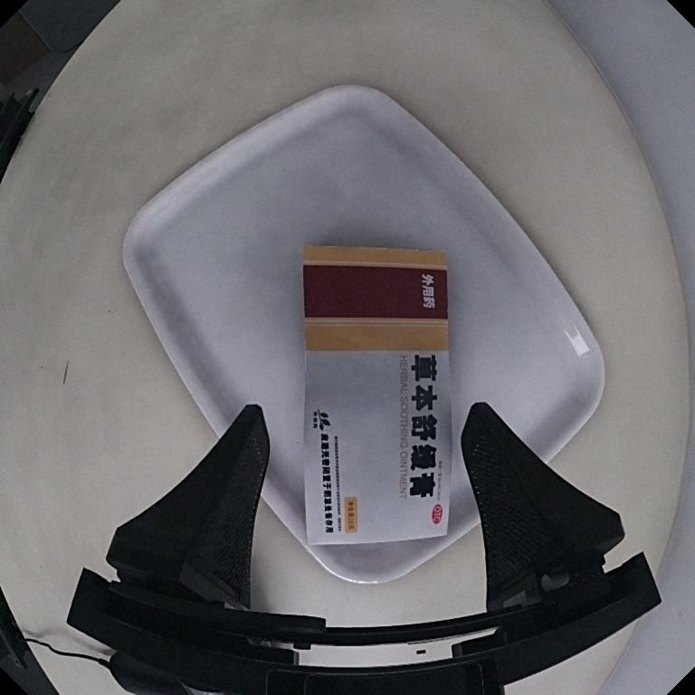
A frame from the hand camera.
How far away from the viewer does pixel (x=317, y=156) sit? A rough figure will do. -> 7 inches.
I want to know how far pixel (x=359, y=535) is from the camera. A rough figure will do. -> 5 inches.
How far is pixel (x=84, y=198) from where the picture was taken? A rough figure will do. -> 7 inches.
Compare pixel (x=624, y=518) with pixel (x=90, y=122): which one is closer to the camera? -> Pixel (x=624, y=518).
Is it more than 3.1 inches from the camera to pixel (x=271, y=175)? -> Yes.
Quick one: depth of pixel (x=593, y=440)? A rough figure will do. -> 6 inches.
